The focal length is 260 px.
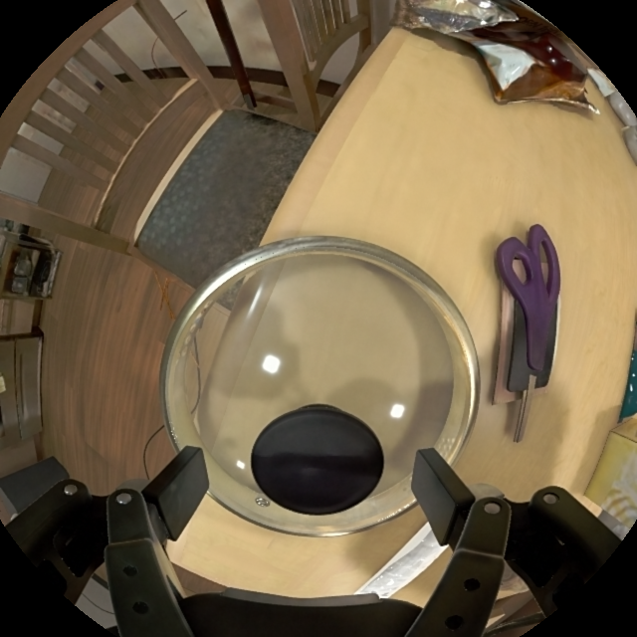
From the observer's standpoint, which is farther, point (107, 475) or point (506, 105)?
point (107, 475)

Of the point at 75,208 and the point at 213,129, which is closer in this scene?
the point at 213,129

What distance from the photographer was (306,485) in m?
0.088

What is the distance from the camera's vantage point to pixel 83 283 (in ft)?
3.105

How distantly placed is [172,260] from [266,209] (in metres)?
0.223

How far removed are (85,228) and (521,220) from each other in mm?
677

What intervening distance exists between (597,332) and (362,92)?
0.342 meters

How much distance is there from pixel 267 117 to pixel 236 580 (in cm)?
81.8

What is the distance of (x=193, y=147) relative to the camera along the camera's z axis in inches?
18.86

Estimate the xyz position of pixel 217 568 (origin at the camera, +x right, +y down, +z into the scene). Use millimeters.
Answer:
(-116, 287, 182)

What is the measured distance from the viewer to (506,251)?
0.488 ft

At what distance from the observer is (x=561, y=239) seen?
163 millimetres

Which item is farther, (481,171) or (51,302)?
(51,302)

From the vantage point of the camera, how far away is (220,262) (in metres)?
0.475

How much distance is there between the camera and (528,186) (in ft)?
0.530

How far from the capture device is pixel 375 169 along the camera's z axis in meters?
0.164

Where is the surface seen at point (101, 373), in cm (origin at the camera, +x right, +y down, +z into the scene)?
(-109.5, 27.8, 96.4)
